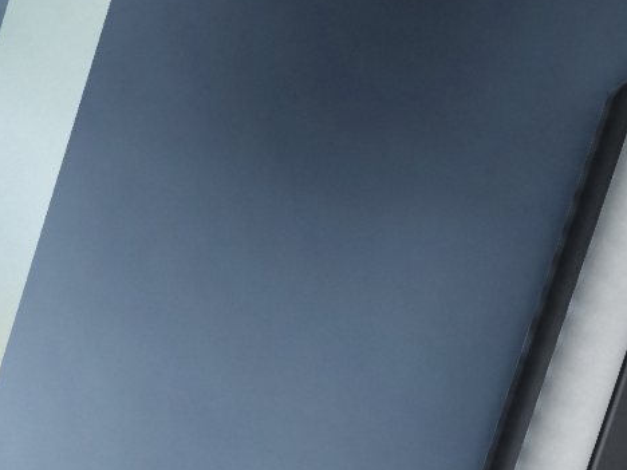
**What's the range from the camera to the surface at [48, 11]? [cm]**
94.3

**What's the range from the camera to the surface at [587, 267]? [cm]**
78.6

**What's the range from the camera to the surface at [12, 220]? [cm]**
94.4

**What's the range from the camera to the surface at [608, 303]? [cm]**
75.4

**What's the range from the camera to the surface at [562, 364]? [cm]**
77.4

**What's the range from the camera to the surface at [545, 289]? [cm]**
86.5

**Between the surface at [545, 289] and the surface at [48, 11], how far is it? [cm]**
54.9

